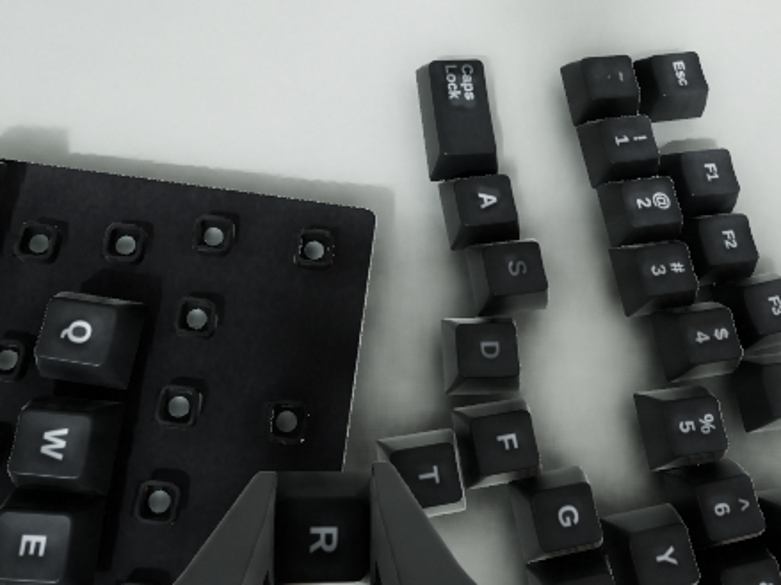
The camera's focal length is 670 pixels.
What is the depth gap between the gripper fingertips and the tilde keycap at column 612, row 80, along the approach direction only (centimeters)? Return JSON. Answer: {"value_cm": 9}
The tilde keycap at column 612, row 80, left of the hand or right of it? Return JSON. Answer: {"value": "right"}
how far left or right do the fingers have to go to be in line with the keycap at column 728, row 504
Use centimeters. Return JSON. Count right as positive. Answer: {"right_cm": 9}
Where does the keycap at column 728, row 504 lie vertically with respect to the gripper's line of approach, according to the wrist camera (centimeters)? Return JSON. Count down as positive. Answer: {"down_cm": 3}
